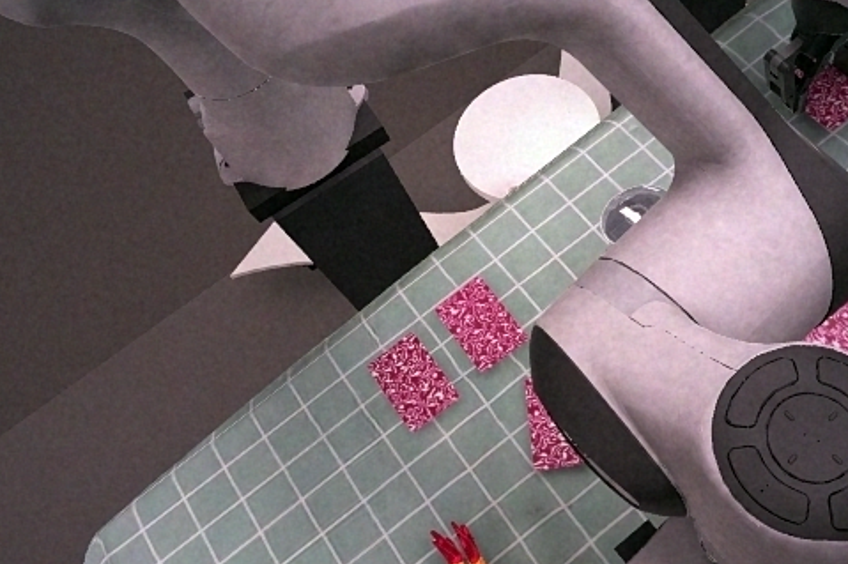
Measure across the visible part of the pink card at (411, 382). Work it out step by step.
Real size ≈ 5.6 cm
Opposite edges: (389, 399), (437, 364)
Apparent size = √((437 − 389)² + (399 − 364)²) = 59 px
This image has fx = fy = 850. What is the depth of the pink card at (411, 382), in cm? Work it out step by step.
Depth = focal length × real size / apparent size = 850 × 5.6 / 59 = 80.7 cm
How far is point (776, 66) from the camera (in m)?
0.73
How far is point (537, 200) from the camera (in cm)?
86.8
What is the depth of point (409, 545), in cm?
74.8
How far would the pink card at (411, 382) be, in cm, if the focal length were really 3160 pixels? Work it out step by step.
Depth = focal length × real size / apparent size = 3160 × 5.6 / 59 = 299.9 cm
